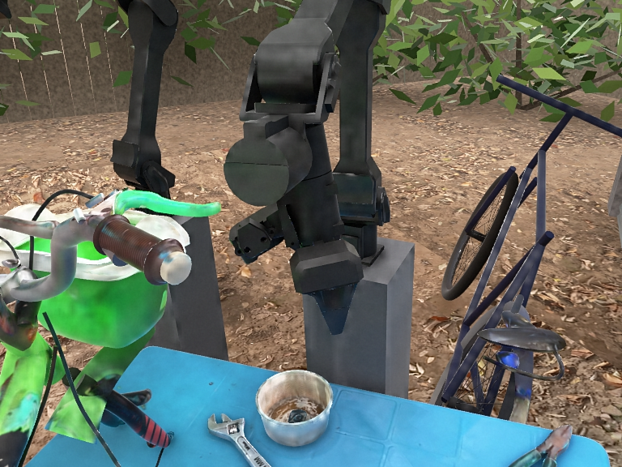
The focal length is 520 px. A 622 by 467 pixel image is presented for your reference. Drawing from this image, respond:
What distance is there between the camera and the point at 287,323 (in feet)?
7.073

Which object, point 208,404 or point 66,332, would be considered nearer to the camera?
point 66,332

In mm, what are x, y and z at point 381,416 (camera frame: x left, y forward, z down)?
(-104, 775, 270)

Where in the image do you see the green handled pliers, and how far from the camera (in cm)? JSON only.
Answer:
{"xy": [561, 433], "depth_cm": 71.8}

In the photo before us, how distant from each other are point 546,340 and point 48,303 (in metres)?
0.860

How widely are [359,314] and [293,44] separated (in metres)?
0.449

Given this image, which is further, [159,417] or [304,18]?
[159,417]

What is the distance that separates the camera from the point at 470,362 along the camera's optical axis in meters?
1.269

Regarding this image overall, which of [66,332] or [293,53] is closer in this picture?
[293,53]

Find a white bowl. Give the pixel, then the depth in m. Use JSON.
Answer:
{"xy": [268, 398], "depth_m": 0.784}

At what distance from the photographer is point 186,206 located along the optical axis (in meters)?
0.405

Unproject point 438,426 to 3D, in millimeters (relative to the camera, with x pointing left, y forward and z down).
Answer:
(-183, 753, 277)

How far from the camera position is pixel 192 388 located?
84.6cm

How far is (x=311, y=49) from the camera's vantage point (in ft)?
1.485

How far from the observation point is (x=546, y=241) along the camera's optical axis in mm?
1281

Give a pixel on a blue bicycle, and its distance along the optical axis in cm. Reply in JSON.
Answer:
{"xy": [472, 341], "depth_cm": 145.2}

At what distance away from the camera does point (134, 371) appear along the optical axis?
0.890m

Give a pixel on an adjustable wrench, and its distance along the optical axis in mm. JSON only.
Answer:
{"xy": [238, 437], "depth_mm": 736}

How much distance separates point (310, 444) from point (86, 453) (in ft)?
1.037

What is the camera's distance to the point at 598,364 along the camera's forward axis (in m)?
1.935

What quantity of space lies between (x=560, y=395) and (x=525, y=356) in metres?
0.877
